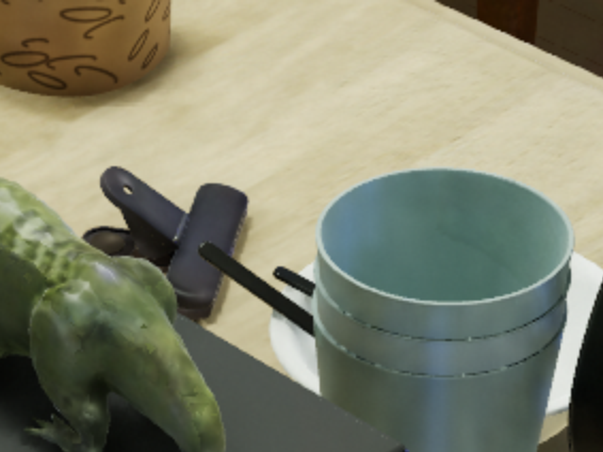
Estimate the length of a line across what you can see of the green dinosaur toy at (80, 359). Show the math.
Physical size: about 6.3 cm
Edge pixels: (36, 434), (141, 258)
Size in the image = sqrt((141 - 36)^2 + (434 - 258)^2) = 205 px
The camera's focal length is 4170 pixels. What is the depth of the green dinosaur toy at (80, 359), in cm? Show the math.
Distance = focal length * physical size / size in the image = 4170 * 6.3 / 205 = 128.2 cm
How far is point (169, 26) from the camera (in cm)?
184.1
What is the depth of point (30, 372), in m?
1.28
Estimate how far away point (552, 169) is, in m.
1.78
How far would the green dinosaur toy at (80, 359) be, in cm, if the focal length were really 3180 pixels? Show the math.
Distance = focal length * physical size / size in the image = 3180 * 6.3 / 205 = 97.7 cm
